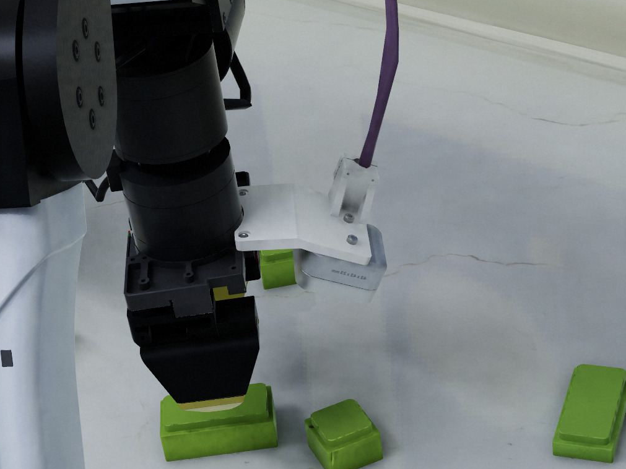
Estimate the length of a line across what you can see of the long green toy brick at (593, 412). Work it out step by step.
Real size ≈ 3.3 cm
Edges: (562, 405), (623, 420)
Apparent size = √((623 - 562)² + (420 - 405)²) = 63 px
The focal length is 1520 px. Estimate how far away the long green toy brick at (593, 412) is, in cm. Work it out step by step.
Distance = focal length · real size / apparent size = 1520 · 3.3 / 63 = 79.6 cm
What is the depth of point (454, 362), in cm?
88.6
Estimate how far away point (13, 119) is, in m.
0.43
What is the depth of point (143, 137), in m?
0.72
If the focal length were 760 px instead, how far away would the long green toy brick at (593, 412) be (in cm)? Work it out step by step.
Distance = focal length · real size / apparent size = 760 · 3.3 / 63 = 39.8 cm
